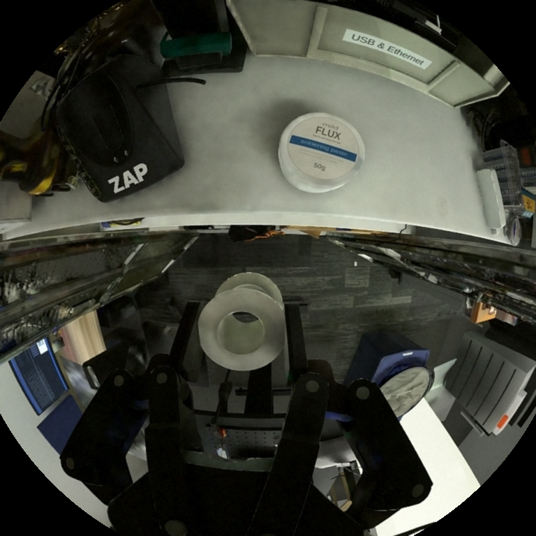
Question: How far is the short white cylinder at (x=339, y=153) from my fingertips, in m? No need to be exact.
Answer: 0.11 metres

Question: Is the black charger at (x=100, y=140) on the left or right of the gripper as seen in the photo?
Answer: left

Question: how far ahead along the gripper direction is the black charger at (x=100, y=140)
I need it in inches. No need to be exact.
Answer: 3 inches

